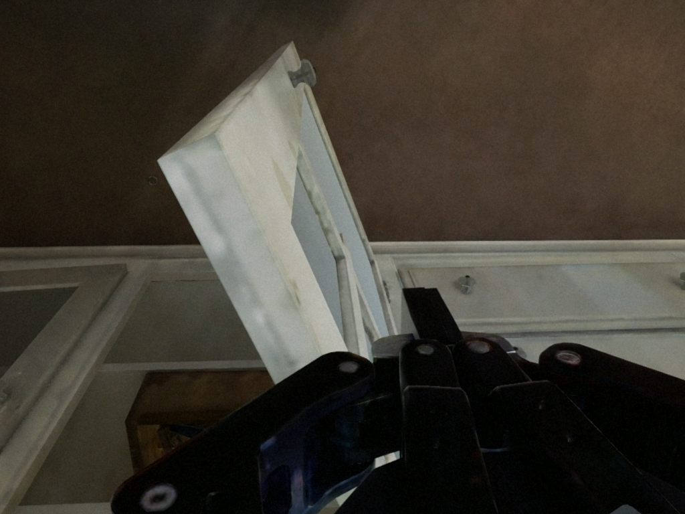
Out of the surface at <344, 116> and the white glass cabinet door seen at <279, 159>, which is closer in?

the white glass cabinet door seen at <279, 159>

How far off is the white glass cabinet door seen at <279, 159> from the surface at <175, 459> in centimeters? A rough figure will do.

23 cm

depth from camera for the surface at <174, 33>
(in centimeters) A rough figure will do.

107 cm

